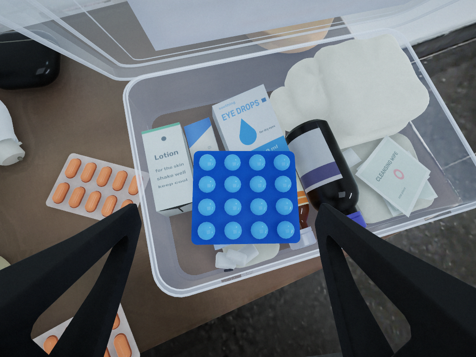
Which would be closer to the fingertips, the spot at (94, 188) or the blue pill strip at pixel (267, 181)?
the blue pill strip at pixel (267, 181)
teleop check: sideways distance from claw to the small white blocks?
9 millimeters right
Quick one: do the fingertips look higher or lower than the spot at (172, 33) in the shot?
lower
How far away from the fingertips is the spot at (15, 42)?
255 millimeters
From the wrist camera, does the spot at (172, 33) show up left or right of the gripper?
left
